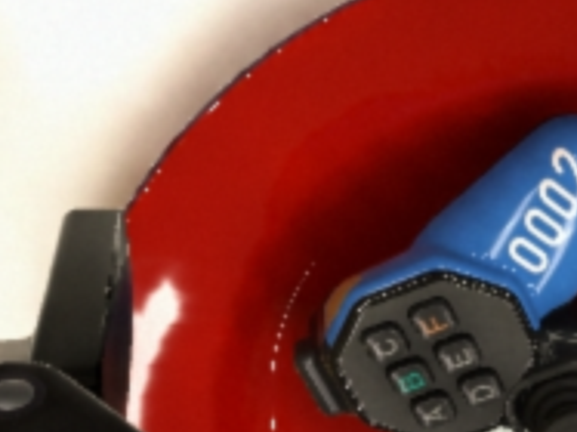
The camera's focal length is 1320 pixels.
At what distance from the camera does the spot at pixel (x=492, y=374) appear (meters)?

0.306 meters

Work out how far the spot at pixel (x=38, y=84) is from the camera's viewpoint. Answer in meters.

0.323 meters

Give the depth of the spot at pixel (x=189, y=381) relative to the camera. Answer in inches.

13.4 inches

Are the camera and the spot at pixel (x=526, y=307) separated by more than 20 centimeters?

Yes

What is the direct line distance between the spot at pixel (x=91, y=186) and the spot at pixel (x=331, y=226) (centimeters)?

6.2 centimeters

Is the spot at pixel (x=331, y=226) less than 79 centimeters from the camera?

Yes

